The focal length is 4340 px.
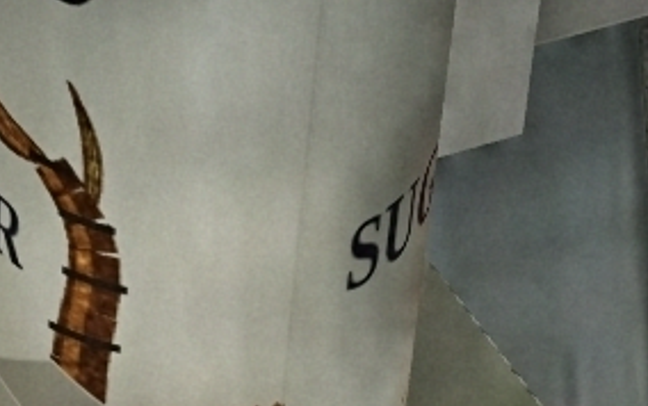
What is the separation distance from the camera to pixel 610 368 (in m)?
1.263

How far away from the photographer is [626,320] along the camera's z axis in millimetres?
1261

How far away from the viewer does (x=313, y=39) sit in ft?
2.050

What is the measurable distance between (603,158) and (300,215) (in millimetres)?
599

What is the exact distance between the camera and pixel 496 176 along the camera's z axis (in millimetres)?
1224

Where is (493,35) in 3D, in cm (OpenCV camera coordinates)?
(3.1, -3.0, 79.0)

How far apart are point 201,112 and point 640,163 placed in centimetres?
62.6

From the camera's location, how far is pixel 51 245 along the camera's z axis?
0.654 metres

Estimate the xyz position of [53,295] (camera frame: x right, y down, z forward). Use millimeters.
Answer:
(-41, 14, 660)

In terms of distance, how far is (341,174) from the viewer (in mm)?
645

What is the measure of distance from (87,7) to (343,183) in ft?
0.166

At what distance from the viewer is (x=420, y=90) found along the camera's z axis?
651 mm

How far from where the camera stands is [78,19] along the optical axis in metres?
0.625

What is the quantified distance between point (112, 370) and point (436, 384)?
4.57 inches
